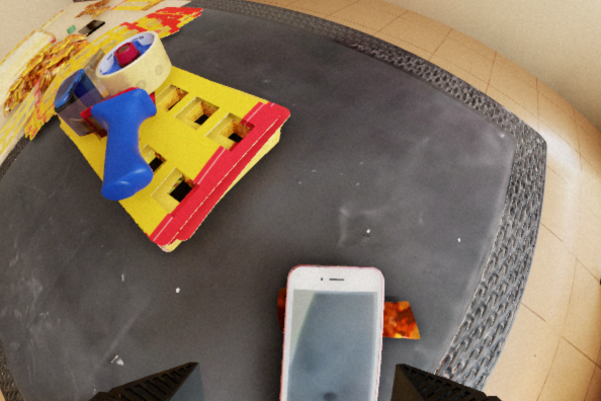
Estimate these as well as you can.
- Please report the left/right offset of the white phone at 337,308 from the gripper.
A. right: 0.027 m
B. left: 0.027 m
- A.
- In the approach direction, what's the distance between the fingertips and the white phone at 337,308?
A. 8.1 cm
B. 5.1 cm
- B.
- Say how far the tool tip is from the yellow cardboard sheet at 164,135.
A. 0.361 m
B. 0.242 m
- B.
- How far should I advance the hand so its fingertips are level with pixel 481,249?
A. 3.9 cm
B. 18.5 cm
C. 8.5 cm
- C.
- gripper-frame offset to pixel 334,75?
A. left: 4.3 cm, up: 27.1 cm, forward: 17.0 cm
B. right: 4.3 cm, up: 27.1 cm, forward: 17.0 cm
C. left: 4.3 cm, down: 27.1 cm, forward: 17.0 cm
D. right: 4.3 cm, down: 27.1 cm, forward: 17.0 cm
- B.
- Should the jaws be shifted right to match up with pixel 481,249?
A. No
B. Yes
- B.
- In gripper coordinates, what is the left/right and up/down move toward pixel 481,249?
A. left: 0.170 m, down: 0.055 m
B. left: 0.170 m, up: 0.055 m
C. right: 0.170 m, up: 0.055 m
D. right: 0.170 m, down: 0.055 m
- C.
